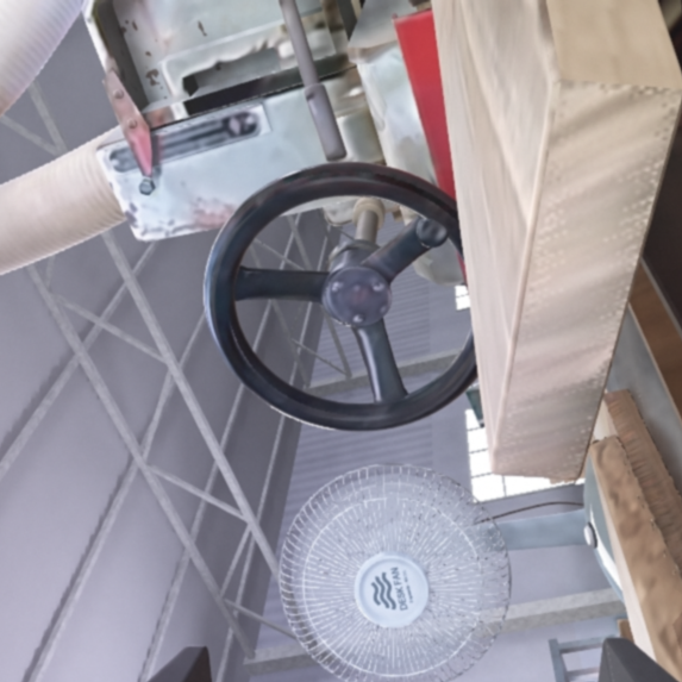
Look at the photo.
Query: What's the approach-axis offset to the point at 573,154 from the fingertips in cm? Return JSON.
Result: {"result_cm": 4.3}
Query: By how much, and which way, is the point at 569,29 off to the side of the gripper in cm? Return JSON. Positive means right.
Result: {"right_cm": 2.5}
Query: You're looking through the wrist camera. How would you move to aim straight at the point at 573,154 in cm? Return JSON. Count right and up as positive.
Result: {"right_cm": 2.6, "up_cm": 6.2}
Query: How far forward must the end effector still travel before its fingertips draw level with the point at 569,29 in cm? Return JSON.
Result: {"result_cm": 5.0}
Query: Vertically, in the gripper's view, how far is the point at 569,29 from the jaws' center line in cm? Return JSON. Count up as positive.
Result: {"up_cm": 7.9}
